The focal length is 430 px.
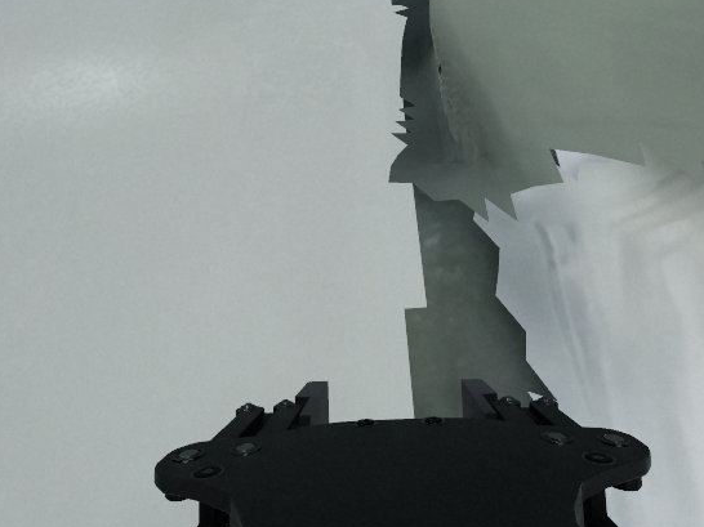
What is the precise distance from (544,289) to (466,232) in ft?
0.163

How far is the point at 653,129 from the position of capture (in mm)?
150

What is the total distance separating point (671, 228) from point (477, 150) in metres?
0.082

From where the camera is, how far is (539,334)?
0.570ft

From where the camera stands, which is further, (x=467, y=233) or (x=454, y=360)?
(x=467, y=233)

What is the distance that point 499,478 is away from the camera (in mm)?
69

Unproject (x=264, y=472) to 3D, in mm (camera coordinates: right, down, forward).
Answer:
(-14, 35, 77)

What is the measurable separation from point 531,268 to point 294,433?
128 mm

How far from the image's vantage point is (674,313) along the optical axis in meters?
0.148

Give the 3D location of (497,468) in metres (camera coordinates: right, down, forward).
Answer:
(0.024, 0.034, 0.072)

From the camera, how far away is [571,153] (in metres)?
0.211

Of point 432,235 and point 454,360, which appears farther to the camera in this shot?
point 432,235

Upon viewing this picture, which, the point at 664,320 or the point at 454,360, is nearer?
the point at 664,320

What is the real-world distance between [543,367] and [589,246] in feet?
0.178

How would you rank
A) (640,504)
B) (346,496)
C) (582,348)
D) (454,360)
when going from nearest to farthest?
1. (346,496)
2. (640,504)
3. (582,348)
4. (454,360)

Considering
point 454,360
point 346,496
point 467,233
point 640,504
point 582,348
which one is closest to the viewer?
point 346,496

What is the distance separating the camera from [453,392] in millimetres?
183

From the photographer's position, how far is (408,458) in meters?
0.079

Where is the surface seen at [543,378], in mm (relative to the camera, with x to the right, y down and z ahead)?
(77, 45, 171)

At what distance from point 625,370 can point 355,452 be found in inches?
4.82

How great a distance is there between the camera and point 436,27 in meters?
0.164

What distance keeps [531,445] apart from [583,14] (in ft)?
0.537

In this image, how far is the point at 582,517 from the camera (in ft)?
0.212
